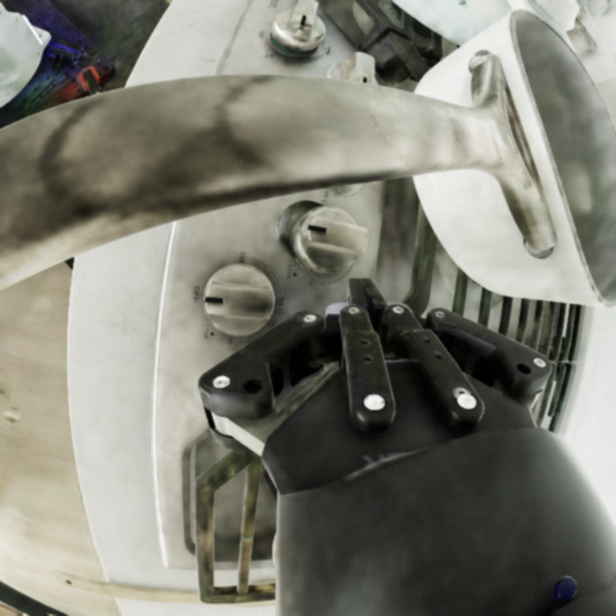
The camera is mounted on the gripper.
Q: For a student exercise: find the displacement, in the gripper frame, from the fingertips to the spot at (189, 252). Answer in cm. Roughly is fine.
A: Left 11 cm / up 2 cm / forward 3 cm.
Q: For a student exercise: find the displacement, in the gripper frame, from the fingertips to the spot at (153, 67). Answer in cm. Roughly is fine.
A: Left 15 cm / up 16 cm / forward 8 cm.
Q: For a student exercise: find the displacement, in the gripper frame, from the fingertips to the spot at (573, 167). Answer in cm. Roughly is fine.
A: Right 22 cm / up 10 cm / forward 7 cm.
